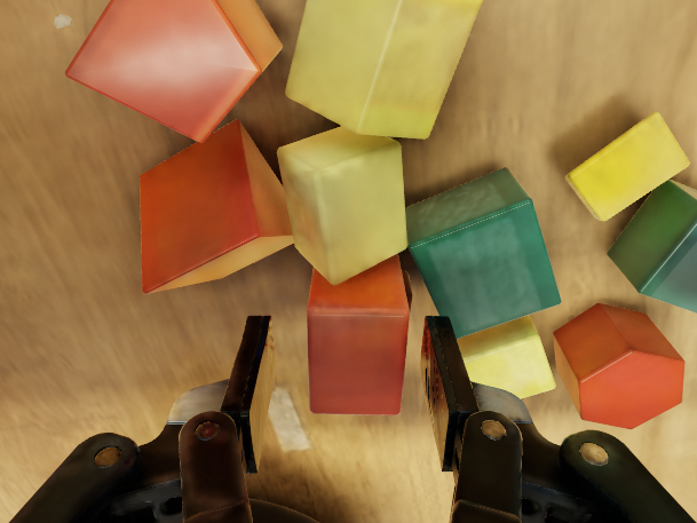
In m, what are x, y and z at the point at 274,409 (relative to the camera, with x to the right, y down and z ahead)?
(-0.033, 0.066, 0.225)

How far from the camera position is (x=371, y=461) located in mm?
243

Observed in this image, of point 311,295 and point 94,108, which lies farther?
point 94,108

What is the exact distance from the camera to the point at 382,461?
0.797ft

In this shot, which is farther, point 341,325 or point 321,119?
point 321,119

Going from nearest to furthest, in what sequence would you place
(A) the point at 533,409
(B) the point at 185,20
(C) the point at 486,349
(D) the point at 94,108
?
(B) the point at 185,20
(D) the point at 94,108
(C) the point at 486,349
(A) the point at 533,409

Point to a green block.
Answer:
[474, 272]

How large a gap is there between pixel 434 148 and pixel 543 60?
0.040 meters

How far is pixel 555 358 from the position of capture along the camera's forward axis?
20.6 cm

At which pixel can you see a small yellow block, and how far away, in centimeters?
(651, 157), 14.4 centimeters

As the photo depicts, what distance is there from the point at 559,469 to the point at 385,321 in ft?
0.168

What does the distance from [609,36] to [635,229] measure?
0.063 meters

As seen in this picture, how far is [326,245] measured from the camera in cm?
13.4

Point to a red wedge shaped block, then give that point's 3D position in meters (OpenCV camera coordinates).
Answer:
(221, 218), at (-0.036, -0.012, 0.142)

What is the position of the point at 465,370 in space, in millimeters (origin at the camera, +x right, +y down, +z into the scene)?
(29, 27, 126)

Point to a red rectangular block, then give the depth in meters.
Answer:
(345, 355), 0.137 meters

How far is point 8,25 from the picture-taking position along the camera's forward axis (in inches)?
5.71

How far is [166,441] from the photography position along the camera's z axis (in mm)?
110

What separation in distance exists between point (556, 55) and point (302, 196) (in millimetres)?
86

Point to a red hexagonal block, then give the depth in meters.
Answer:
(639,374), 0.174 meters

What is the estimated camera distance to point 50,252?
0.184 metres

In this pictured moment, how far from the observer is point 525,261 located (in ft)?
0.501
